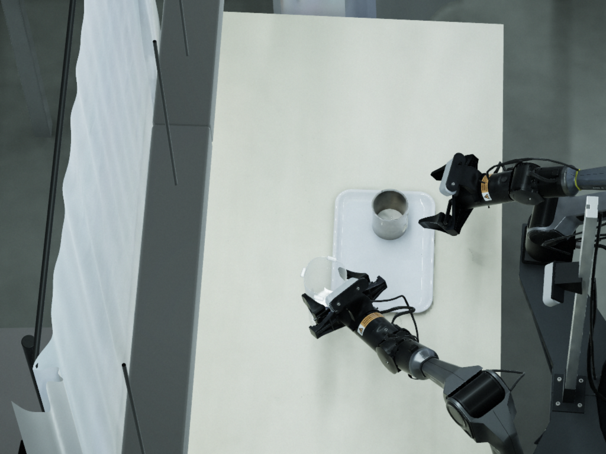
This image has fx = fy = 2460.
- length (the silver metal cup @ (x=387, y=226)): 0.1 m
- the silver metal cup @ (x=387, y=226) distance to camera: 4.7 m
